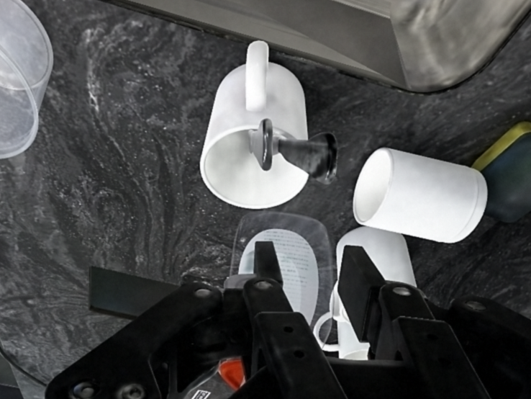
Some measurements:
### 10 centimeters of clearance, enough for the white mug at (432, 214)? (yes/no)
Yes

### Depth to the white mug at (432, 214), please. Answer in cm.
34.5 centimeters

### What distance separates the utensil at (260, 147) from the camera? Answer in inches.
6.7 inches

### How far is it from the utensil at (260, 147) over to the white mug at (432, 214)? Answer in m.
0.239 meters

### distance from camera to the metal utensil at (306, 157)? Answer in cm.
19.2 centimeters

